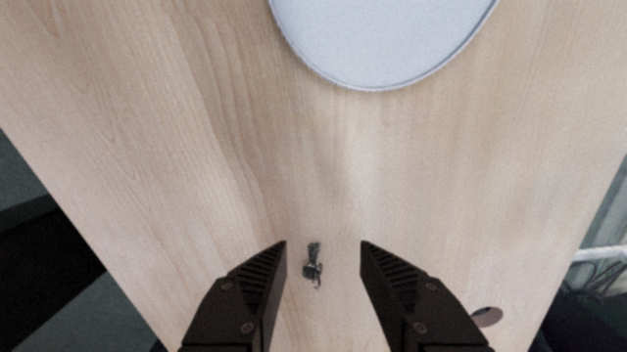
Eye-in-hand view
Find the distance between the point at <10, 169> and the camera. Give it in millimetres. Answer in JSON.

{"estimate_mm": 849}

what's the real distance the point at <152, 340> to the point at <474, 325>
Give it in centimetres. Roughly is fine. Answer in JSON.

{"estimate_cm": 207}

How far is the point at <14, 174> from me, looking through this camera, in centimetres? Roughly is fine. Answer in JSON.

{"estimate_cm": 86}

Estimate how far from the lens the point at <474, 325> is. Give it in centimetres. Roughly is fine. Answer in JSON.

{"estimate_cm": 7}

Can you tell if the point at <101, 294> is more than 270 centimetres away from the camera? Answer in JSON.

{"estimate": false}

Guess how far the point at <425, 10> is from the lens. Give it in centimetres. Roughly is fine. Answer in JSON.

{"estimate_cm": 14}

